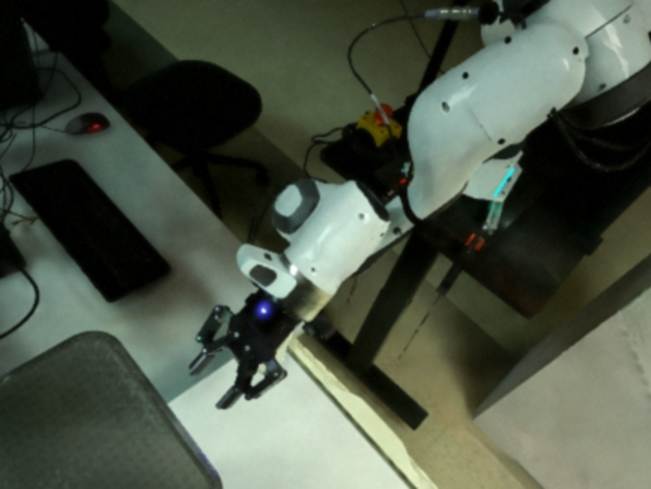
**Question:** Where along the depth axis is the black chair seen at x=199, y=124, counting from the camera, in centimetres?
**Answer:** 174.6cm.

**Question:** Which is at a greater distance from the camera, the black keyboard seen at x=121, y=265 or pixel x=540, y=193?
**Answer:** Pixel x=540, y=193.

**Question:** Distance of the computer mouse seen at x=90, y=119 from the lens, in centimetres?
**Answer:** 125.0cm.

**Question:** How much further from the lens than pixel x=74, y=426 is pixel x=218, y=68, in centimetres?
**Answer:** 166.8cm.

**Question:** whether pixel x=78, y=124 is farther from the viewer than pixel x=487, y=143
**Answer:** Yes.

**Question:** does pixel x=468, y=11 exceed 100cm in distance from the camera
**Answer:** No.

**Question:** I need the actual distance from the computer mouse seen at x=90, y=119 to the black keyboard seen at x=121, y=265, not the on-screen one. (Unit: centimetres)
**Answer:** 50.4cm.

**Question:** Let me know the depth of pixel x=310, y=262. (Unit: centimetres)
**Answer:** 56.6cm.

